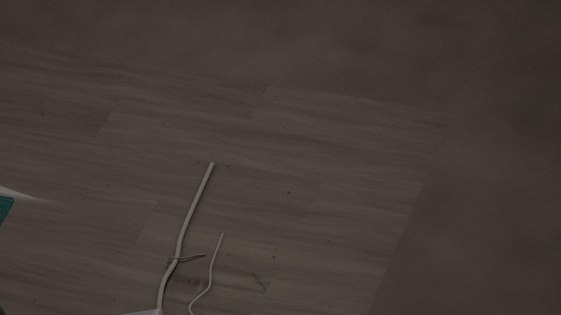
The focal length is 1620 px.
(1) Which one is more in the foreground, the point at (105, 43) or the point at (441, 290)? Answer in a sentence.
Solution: I'd say the point at (441, 290).
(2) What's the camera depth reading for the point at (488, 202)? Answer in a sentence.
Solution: The camera is 3.52m from the point at (488, 202).
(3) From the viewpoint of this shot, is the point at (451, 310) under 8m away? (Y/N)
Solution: Y
